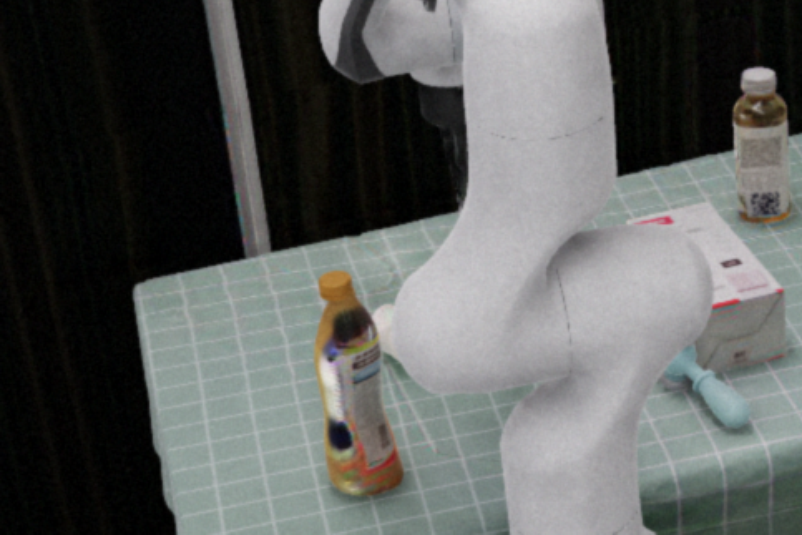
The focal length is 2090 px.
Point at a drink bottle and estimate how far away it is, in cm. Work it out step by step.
Position in the image: (762, 150)
Edge pixels: (759, 96), (765, 222)
Span in pixels = √((765 − 759)² + (222 − 96)²) = 126 px
Real span ≈ 15.3 cm
Distance = focal length × real span / span in pixels = 2090 × 15.3 / 126 = 253.8 cm
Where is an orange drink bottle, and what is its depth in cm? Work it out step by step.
Position in the image: (344, 401)
Edge pixels: (322, 399), (381, 389)
Span in pixels = √((381 − 322)² + (399 − 389)²) = 60 px
Real span ≈ 5.7 cm
Distance = focal length × real span / span in pixels = 2090 × 5.7 / 60 = 198.6 cm
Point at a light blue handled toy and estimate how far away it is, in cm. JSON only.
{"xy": [726, 412], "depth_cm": 205.9}
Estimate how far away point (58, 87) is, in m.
2.426
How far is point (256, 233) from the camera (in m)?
2.661
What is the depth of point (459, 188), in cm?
209.4
